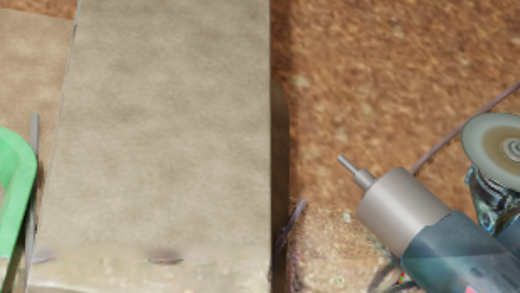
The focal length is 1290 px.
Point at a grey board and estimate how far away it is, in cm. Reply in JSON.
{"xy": [142, 88], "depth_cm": 88.5}
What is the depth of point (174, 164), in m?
0.837
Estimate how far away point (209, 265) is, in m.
0.780
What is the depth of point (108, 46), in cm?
91.0
